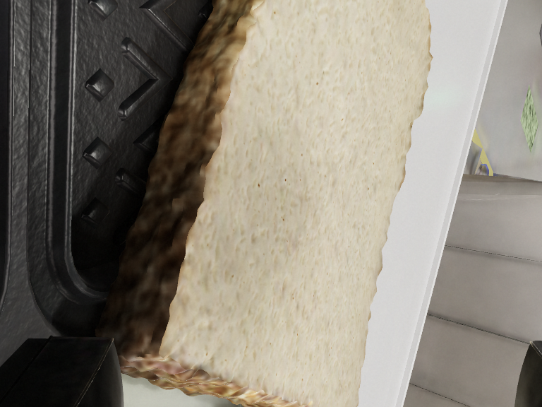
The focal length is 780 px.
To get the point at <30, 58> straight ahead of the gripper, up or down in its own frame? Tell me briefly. Move up.
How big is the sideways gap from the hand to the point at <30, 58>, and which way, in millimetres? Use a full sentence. The TCP must translate sideways to align with the point at <30, 58>, by 45mm to the left.
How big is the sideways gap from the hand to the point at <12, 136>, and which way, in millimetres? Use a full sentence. The TCP must translate sideways to align with the point at <12, 136>, by 48mm to the left.
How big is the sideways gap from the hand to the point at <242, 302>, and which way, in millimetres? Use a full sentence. The TCP must translate sideways to align with the point at <242, 302>, by 15mm to the left.
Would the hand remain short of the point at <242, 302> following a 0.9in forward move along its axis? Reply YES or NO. YES
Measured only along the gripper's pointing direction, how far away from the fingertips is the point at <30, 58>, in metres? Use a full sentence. The along-axis distance from the fingertips to the point at <30, 58> works out to 0.022m.
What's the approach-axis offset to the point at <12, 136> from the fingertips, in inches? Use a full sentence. Along the gripper's pointing direction, the point at <12, 136> lies ahead of the fingertips by 0.7in.
